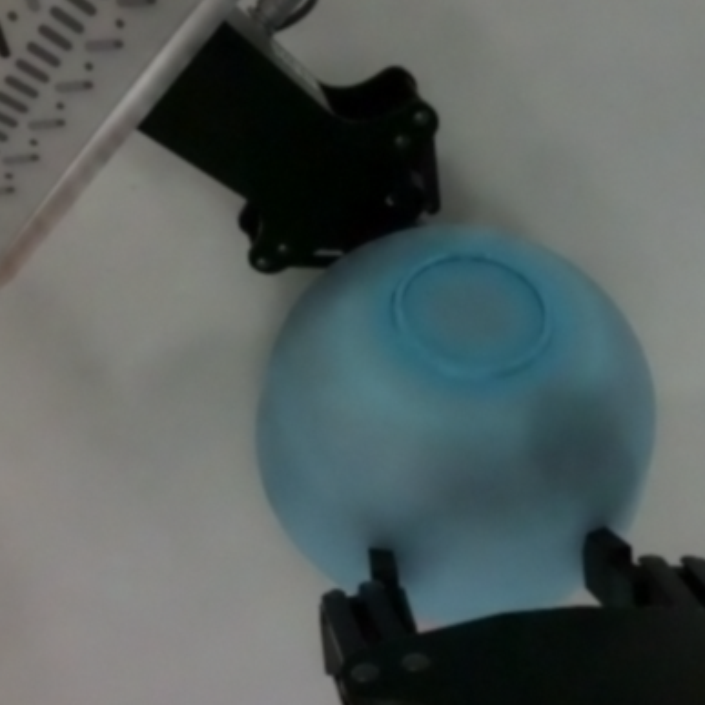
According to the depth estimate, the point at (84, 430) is 284 mm from the camera.
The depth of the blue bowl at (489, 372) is 181 mm.
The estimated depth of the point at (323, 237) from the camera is 248 mm.
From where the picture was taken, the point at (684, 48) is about 325 mm away.
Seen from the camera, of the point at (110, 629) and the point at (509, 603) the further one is the point at (110, 629).
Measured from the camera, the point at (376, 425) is 183 mm away.
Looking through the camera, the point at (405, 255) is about 212 mm away.
